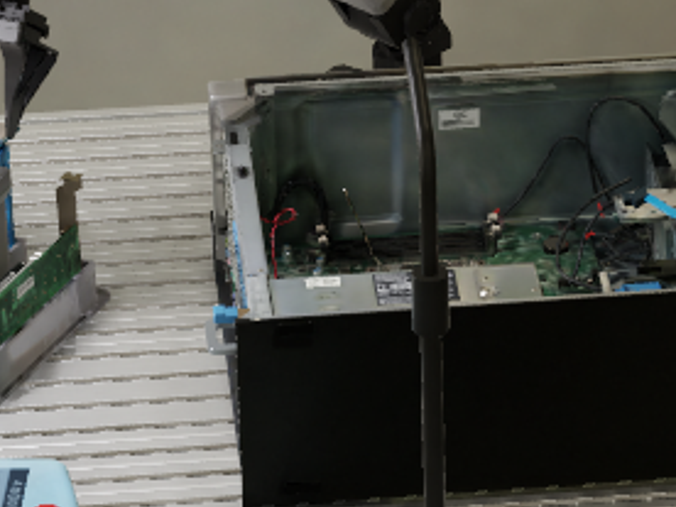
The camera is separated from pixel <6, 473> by 348 centimetres.
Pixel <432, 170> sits 309 centimetres from the camera.
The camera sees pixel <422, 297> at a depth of 313 centimetres.
